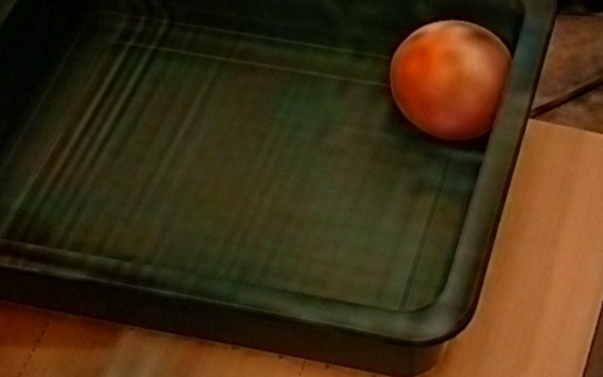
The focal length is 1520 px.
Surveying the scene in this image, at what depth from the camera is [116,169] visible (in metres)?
0.933

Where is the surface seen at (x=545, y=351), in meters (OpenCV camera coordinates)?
(0.133, 0.089, 0.830)

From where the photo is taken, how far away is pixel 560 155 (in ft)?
3.021

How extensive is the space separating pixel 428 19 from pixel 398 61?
0.063 meters

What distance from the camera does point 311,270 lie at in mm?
872

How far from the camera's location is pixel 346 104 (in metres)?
0.954

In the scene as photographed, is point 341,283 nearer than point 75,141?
Yes

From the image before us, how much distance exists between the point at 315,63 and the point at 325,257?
16.0 cm

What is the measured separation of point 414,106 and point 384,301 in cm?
12.0

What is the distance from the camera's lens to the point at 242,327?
2.687 feet

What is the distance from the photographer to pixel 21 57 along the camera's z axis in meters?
0.953

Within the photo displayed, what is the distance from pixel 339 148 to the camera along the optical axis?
0.930m

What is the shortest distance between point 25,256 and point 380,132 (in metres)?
0.245

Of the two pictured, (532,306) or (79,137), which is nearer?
(532,306)

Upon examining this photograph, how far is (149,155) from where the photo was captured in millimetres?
938

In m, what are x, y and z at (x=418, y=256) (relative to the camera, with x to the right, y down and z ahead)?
(0.067, 0.039, 0.874)

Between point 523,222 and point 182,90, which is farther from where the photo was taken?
point 182,90
